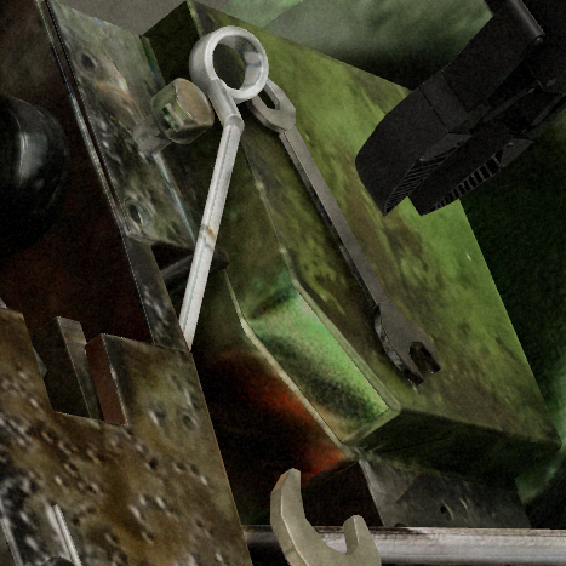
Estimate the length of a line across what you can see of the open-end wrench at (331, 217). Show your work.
Real span ≈ 13.7 cm
Edge pixels: (268, 108), (409, 349)
Apparent span = √((409 - 268)² + (349 - 108)²) = 279 px
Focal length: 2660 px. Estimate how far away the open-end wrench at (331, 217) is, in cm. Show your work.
Depth = focal length · real span / apparent span = 2660 · 13.7 / 279 = 130.6 cm
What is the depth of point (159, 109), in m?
1.24
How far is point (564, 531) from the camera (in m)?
1.23
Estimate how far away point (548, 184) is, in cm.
139.4
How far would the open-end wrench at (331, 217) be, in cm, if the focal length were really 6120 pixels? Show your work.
Depth = focal length · real span / apparent span = 6120 · 13.7 / 279 = 300.5 cm
